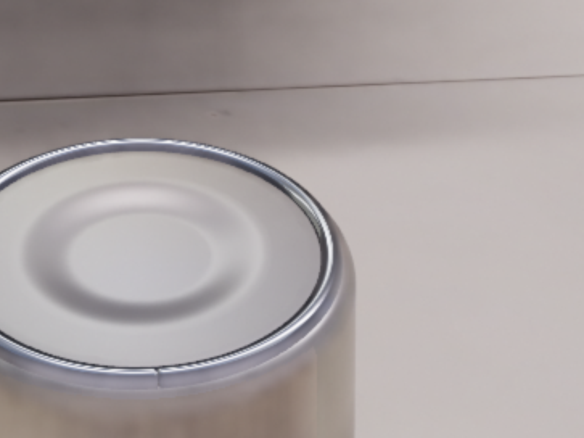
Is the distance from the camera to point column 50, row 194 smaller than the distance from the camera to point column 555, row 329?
yes
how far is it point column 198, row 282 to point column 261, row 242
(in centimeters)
approximately 0.9 centimeters
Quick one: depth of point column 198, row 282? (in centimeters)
approximately 15.8 centimeters
